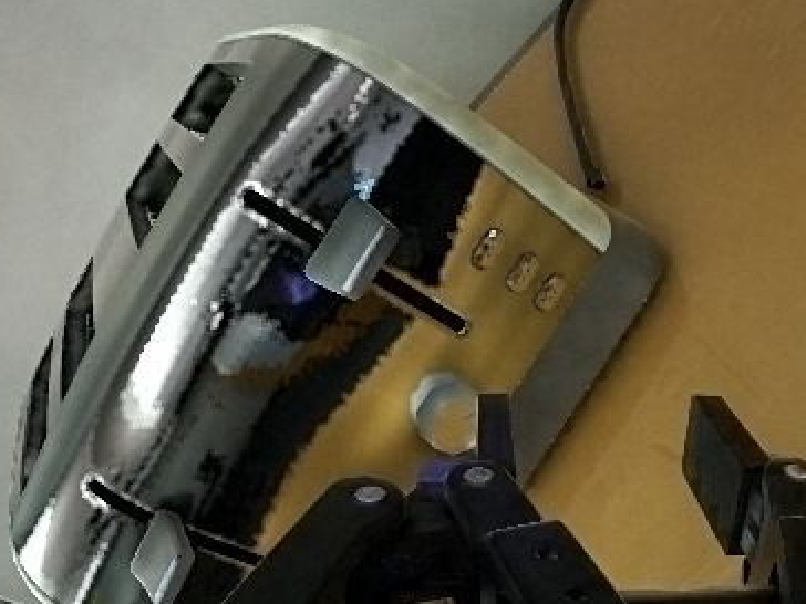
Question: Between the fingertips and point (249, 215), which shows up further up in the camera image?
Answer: Point (249, 215)

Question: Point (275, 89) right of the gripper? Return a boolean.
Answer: False

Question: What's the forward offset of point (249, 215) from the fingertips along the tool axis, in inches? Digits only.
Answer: 3.1

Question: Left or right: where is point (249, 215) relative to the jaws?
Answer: left

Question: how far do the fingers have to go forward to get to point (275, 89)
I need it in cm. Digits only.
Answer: 9.7

